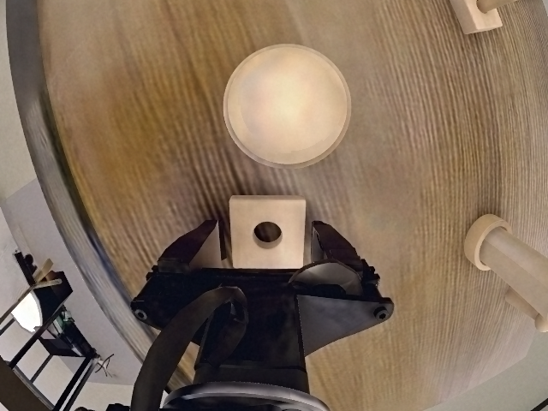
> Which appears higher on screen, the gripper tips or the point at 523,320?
the gripper tips
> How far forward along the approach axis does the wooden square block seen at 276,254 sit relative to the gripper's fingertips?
5 mm
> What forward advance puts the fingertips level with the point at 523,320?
13 mm
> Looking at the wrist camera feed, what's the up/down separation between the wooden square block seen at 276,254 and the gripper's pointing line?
11 mm down
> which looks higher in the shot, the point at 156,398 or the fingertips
the fingertips
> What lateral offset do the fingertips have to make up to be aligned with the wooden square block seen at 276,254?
6 mm right
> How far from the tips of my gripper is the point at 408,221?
93 mm
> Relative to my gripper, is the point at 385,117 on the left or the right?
right
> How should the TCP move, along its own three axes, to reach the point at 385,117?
69 mm right, then 71 mm up, then 14 mm forward
